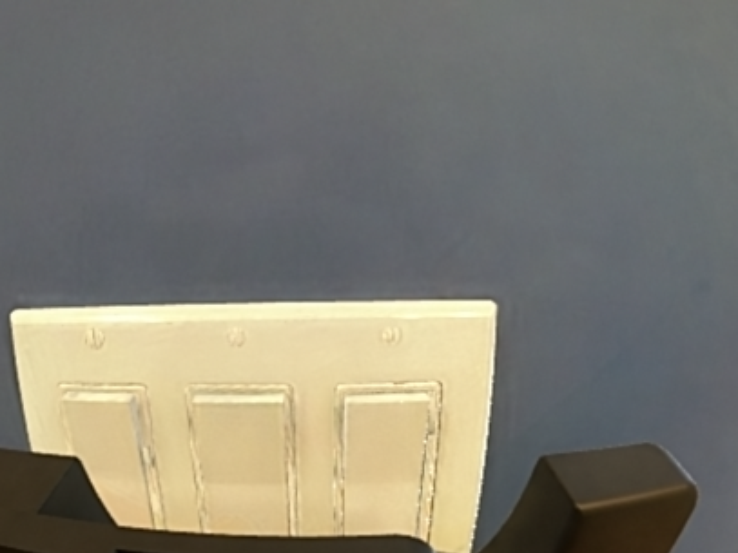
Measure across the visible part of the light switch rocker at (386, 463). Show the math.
Real span: about 2.5 cm
Opposite edges: (344, 462), (422, 464)
Span in the image = sqrt((422 - 344)^2 + (464 - 462)^2) = 78 px
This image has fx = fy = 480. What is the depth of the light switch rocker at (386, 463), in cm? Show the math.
Distance from the camera = focal length * real span / span in the image = 480 * 2.5 / 78 = 15.4 cm
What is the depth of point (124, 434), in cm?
14.4
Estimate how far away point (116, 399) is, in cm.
14.1
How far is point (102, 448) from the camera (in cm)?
14.6
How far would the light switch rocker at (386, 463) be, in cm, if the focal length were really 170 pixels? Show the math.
Distance from the camera = focal length * real span / span in the image = 170 * 2.5 / 78 = 5.4 cm
